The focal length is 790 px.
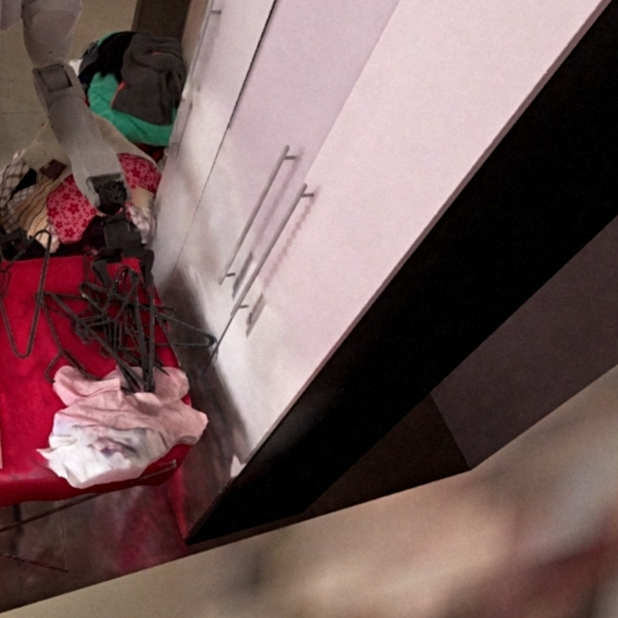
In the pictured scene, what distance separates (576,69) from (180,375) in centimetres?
112.3

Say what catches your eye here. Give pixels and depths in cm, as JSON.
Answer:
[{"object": "crumpled garment", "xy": [113, 447], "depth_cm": 159.9}]

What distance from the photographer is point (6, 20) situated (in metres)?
1.49

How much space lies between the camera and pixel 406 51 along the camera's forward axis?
1.19 meters

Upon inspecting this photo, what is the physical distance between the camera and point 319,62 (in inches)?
55.17

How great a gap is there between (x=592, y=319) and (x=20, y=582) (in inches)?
73.20

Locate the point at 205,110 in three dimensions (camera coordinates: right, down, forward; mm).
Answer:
(-240, -456, 1816)

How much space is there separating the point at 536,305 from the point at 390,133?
5.052 ft

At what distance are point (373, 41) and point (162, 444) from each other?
36.83 inches

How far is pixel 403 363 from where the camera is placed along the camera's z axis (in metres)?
1.72

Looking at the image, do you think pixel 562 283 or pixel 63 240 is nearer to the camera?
pixel 63 240

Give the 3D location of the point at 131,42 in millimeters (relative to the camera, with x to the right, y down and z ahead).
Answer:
(-579, -869, 2539)

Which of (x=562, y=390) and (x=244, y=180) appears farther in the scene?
(x=562, y=390)

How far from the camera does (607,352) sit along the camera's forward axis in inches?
96.43

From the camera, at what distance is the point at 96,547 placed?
2.35m

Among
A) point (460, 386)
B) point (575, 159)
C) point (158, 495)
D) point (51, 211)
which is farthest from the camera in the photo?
point (460, 386)

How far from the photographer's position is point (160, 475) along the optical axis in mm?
1812

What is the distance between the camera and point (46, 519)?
7.662 ft
